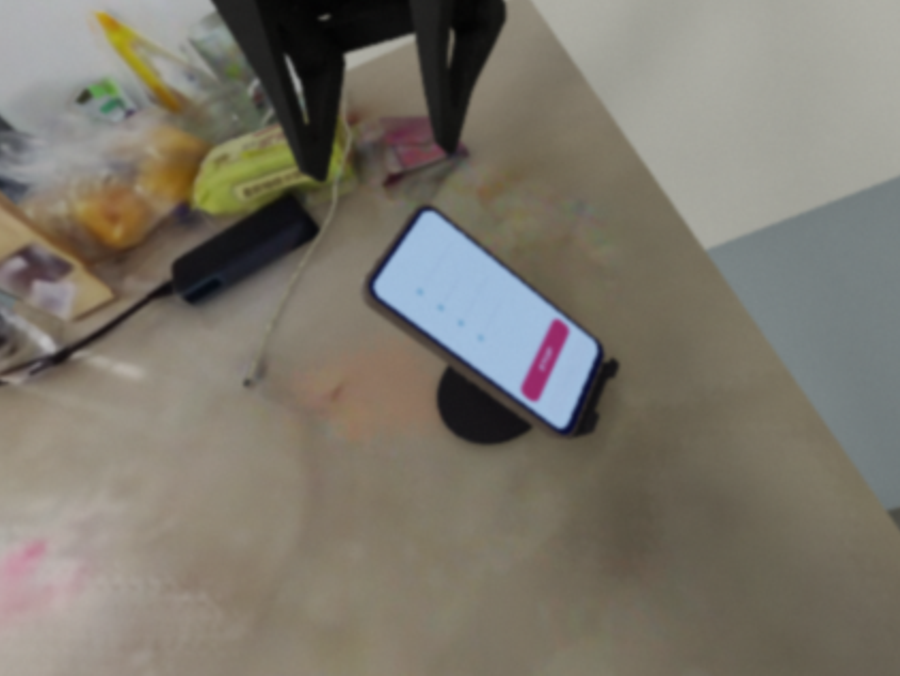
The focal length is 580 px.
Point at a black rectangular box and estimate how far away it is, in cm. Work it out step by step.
Position in the image: (274, 233)
Edge pixels: (158, 300), (307, 211)
Span in the image = √((307 - 158)² + (300 - 211)²) = 174 px
Real span ≈ 19.9 cm
Depth = focal length · real span / span in the image = 580 · 19.9 / 174 = 66.3 cm
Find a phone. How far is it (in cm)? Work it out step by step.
Position in the image: (444, 299)
Edge pixels: (386, 245), (590, 393)
Span in the image = √((590 - 386)² + (393 - 245)²) = 252 px
Real span ≈ 16.8 cm
Depth = focal length · real span / span in the image = 580 · 16.8 / 252 = 38.7 cm
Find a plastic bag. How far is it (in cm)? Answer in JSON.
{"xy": [109, 192], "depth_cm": 73.1}
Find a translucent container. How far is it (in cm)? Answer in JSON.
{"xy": [193, 105], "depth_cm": 85.8}
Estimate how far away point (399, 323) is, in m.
0.341
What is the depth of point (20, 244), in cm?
64.3
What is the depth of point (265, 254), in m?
0.649
